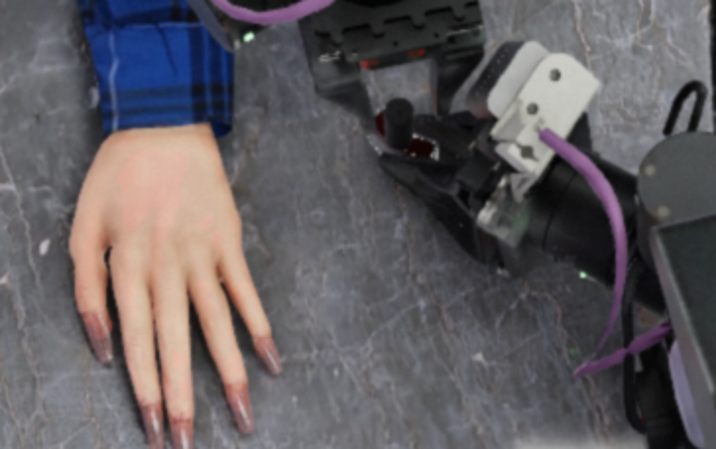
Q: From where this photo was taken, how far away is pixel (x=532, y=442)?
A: 1.65 m.
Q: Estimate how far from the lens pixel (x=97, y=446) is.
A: 1.66 m.
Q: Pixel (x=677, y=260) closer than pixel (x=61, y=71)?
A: Yes.
